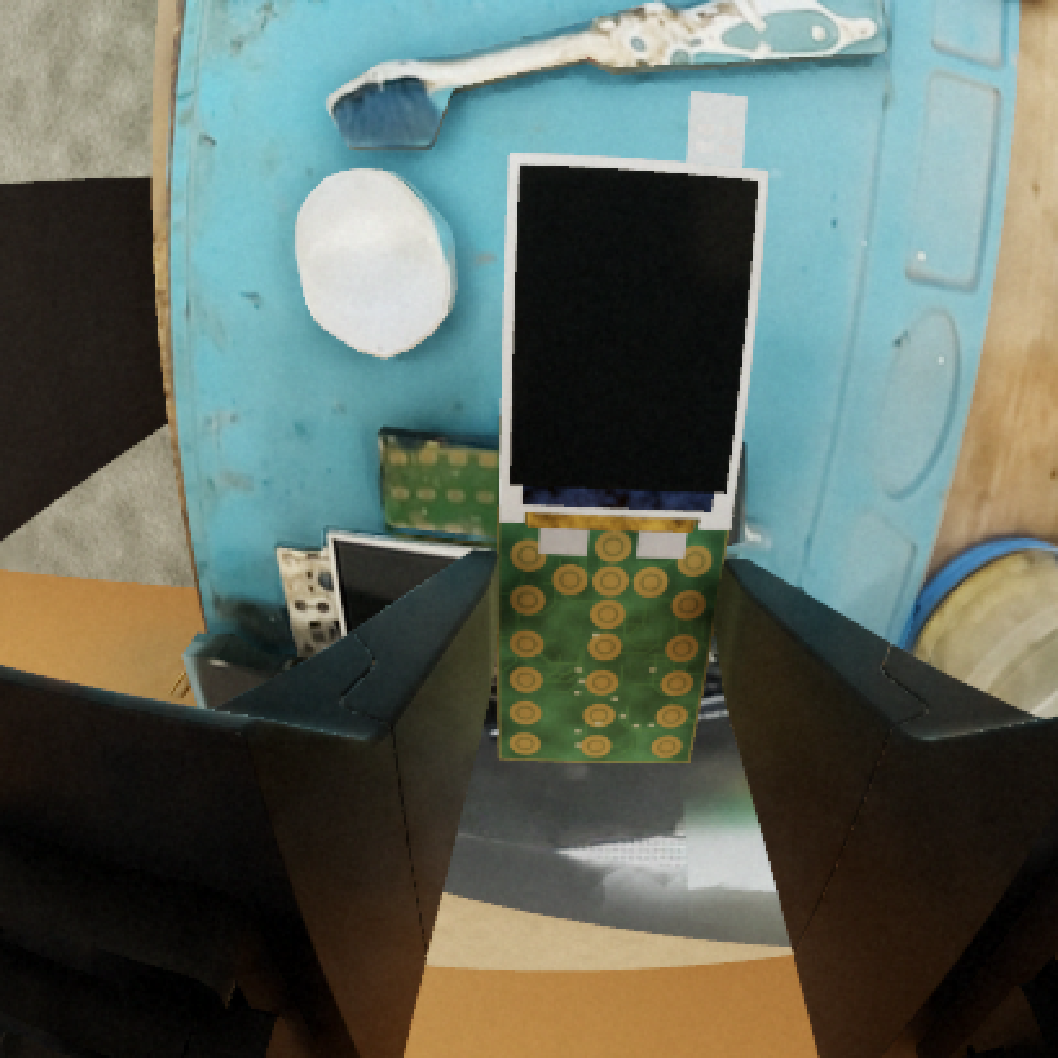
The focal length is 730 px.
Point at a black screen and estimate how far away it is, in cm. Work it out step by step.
Position in the image: (679, 316)
Edges: (625, 517), (638, 157)
Size in the image = sqrt((638 - 625)^2 + (517 - 157)^2) = 360 px
Physical size: about 4.7 cm
Depth = focal length * physical size / size in the image = 730 * 4.7 / 360 = 9.5 cm
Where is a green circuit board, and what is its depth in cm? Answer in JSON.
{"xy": [642, 660], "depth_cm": 11.0}
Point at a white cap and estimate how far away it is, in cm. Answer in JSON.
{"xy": [371, 267], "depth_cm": 16.7}
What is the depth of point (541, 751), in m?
0.116
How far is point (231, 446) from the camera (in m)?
0.195
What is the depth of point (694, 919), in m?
0.240
